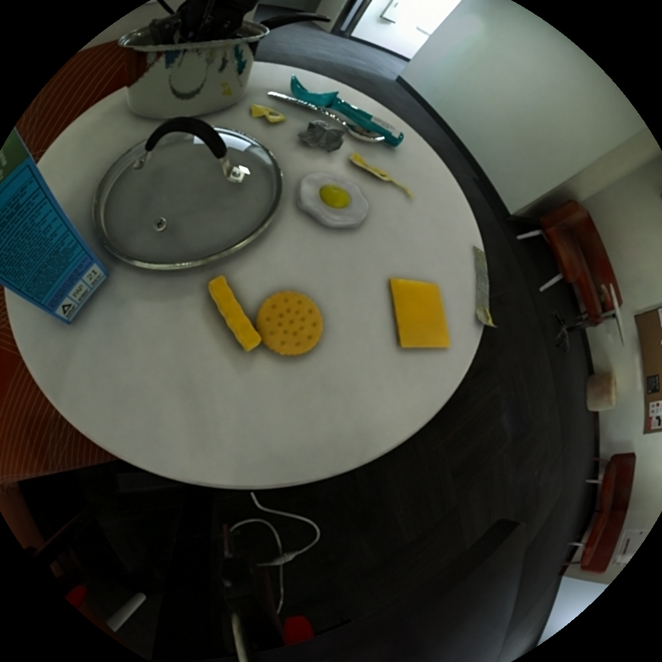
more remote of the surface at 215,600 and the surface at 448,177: the surface at 448,177
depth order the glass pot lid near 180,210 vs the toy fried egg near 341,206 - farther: the toy fried egg
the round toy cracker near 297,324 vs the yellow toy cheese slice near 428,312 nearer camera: the round toy cracker
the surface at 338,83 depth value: 12.6 inches
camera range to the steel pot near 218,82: 6.5 inches
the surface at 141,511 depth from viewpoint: 22.4 inches
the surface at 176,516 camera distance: 24.3 inches
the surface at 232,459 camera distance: 5.8 inches
